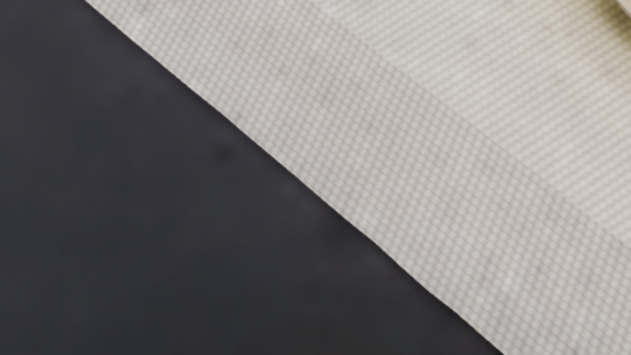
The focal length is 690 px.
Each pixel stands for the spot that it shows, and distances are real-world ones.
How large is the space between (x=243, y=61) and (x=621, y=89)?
105mm

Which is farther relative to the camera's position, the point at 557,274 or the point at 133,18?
the point at 133,18

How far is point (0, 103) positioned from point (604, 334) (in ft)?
0.57

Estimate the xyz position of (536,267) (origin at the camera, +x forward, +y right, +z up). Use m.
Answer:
(0.176, 0.057, -0.023)

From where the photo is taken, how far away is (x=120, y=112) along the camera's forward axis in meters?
0.19

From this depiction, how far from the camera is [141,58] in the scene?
0.20 m

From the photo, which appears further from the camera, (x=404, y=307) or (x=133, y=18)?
(x=133, y=18)

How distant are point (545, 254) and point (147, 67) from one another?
121 mm

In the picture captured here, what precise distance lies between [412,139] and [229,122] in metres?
0.05

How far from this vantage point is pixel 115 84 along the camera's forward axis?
19.6 cm

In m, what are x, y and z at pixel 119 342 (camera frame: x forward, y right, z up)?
(0.176, -0.050, -0.042)

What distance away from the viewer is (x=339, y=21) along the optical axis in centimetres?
19.8

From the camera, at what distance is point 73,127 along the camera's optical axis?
0.19m

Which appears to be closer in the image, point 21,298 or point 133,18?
point 21,298

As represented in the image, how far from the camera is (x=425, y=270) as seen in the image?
6.97 inches

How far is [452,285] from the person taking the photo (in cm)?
17.6

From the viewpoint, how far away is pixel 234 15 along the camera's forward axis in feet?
0.65

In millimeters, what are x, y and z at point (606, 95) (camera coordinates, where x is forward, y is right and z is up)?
(189, 80, 23)

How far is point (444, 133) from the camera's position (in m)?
0.19

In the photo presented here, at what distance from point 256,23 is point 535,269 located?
0.335ft

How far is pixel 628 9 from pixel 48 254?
16.6cm
